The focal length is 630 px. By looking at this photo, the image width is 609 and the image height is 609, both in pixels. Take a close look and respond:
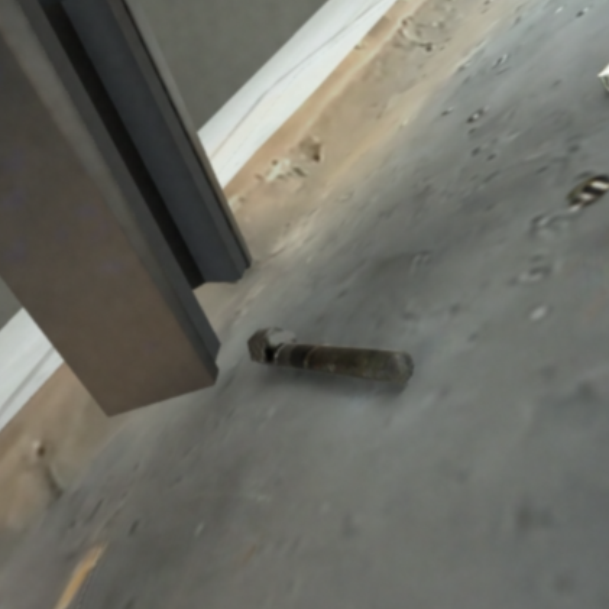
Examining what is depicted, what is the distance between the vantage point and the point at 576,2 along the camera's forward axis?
0.583ft

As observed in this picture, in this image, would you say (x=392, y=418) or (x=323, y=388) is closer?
(x=392, y=418)

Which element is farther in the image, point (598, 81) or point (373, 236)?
point (373, 236)

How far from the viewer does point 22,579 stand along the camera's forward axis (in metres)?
0.162

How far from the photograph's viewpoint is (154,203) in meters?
0.139

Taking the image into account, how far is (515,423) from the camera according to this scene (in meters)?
0.078

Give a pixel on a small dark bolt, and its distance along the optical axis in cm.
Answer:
(376,363), 10.3 cm

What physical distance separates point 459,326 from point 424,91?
0.477 feet

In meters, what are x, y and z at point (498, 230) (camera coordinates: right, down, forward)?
(0.036, -0.014, 0.117)

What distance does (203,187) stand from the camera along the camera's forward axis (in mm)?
137

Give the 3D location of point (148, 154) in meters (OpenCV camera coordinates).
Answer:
(-0.031, -0.030, 0.134)

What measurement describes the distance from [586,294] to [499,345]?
0.014 meters

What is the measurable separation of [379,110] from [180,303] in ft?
0.541

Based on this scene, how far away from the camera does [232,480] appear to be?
0.121m

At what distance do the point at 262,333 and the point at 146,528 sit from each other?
4.7 centimetres

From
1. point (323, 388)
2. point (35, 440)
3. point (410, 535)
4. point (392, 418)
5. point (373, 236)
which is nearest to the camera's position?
point (410, 535)

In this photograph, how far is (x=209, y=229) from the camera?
137 millimetres

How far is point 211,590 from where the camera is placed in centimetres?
10.0
